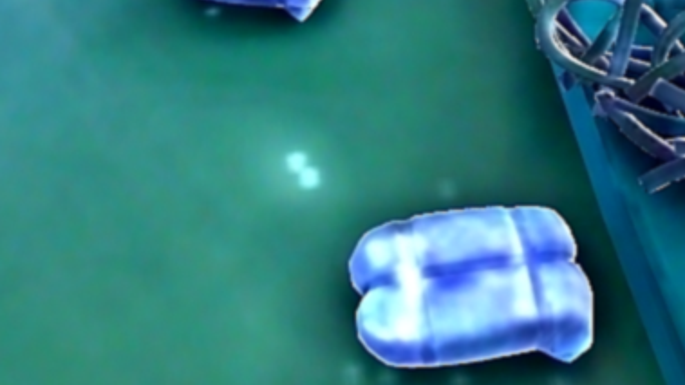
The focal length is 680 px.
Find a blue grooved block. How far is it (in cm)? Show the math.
Location: (505, 275)
Edges: (356, 290), (587, 281)
Size in the image = sqrt((587 - 356)^2 + (290 - 281)^2) = 231 px
Physical size: about 4.9 cm
Distance = focal length * physical size / size in the image = 680 * 4.9 / 231 = 14.4 cm
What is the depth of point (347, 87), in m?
0.193
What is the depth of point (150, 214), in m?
0.171
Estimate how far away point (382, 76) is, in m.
0.195
